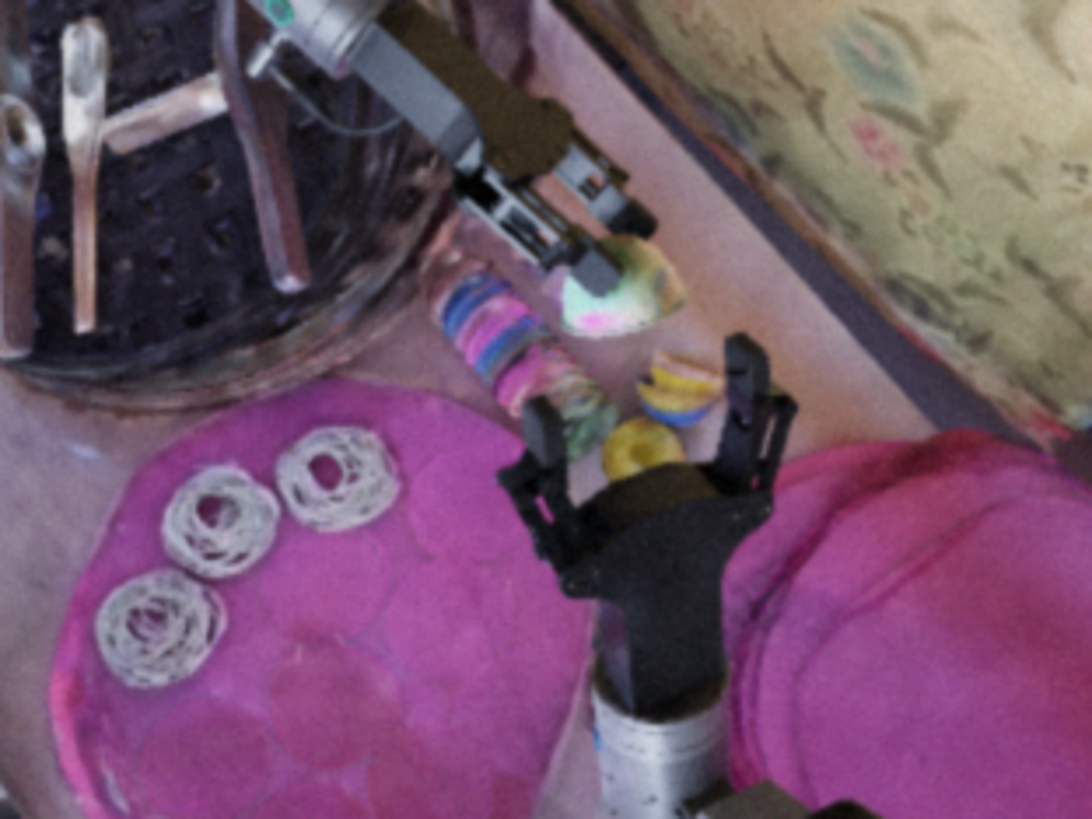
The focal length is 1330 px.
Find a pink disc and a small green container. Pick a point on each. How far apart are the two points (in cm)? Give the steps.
Pink disc: at (355, 806), depth ≈ 88.2 cm
Small green container: at (624, 302), depth ≈ 58.2 cm
Offset across the image ≈ 37.0 cm
Depth offset = 88.2 - 58.2 = 30.0 cm
Total distance = √(offset across the image² + depth offset²) = √(37.0² + 30.0²) = 47.6 cm
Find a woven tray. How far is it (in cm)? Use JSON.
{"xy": [435, 176], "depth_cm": 90.7}
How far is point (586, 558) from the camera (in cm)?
47.4
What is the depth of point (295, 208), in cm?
87.3
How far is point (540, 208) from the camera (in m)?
0.56
